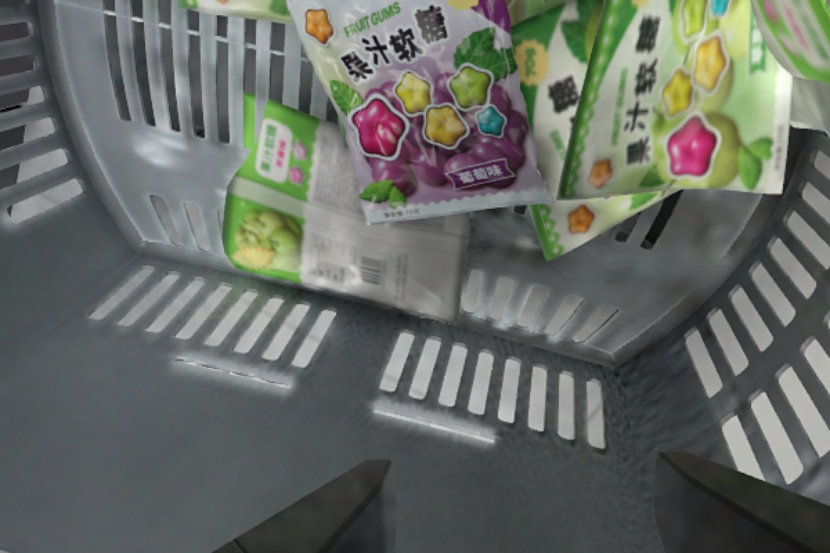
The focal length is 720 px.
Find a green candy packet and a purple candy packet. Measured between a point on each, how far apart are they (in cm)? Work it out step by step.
Green candy packet: pixel (660, 130), depth ≈ 32.2 cm
Purple candy packet: pixel (439, 43), depth ≈ 31.8 cm
Difference in the image plane ≈ 10.5 cm
Depth difference = 32.2 − 31.8 = 0.4 cm
Total distance = √(difference in the image plane² + depth difference²) = √(10.5² + 0.4²) = 10.5 cm
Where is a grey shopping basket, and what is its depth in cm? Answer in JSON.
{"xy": [2, 372], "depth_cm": 34.3}
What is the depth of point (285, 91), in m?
0.387
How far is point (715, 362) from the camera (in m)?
0.369
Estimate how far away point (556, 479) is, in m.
0.352
